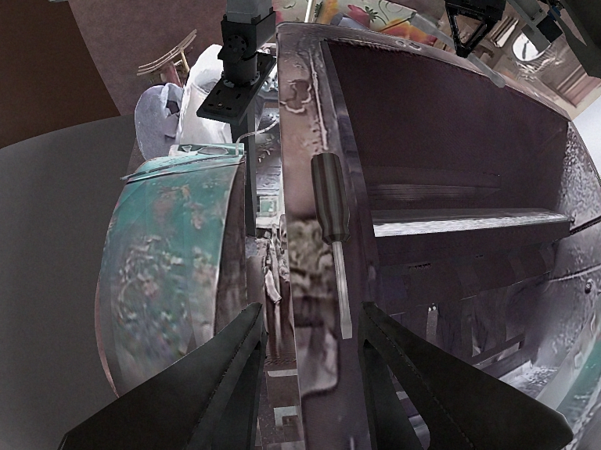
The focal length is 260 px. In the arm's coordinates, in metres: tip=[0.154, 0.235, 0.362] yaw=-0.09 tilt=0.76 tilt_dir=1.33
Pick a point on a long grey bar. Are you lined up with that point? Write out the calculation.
Long grey bar: pixel (419, 21)
Going straight down, the gripper lands at: (275, 315)
Error right in the picture ≈ 0.143 m
Error up in the picture ≈ 0.312 m
Picture right, in the arm's axes = (cos(yaw), sin(yaw)) = (cos(-0.09), sin(-0.09)) = (0.996, -0.090)
Picture up, in the arm's axes = (-sin(yaw), cos(yaw)) = (0.090, 0.996)
Move = error right * picture right + error up * picture up = 0.143 * (0.996, -0.090) + 0.312 * (0.090, 0.996) = (0.171, 0.298) m
New position = tip + move = (0.154, 0.235) + (0.171, 0.298) = (0.325, 0.533) m
Length of the move = sqrt(0.171^2 + 0.298^2) = 0.344 m
Lined up (within 0.02 m)? 0.344 >= 0.02, so no
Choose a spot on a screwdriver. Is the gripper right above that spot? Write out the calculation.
Screwdriver: pixel (336, 217)
Going straight down, the gripper lands at: (275, 315)
Error right in the picture ≈ 0.023 m
Error up in the picture ≈ 0.056 m
Picture right, in the arm's axes = (cos(yaw), sin(yaw)) = (cos(-0.09), sin(-0.09)) = (0.996, -0.090)
Picture up, in the arm's axes = (-sin(yaw), cos(yaw)) = (0.090, 0.996)
Move = error right * picture right + error up * picture up = 0.023 * (0.996, -0.090) + 0.056 * (0.090, 0.996) = (0.028, 0.054) m
New position = tip + move = (0.154, 0.235) + (0.028, 0.054) = (0.182, 0.289) m
Length of the move = sqrt(0.028^2 + 0.054^2) = 0.061 m
Lined up (within 0.02 m)? 0.061 >= 0.02, so no
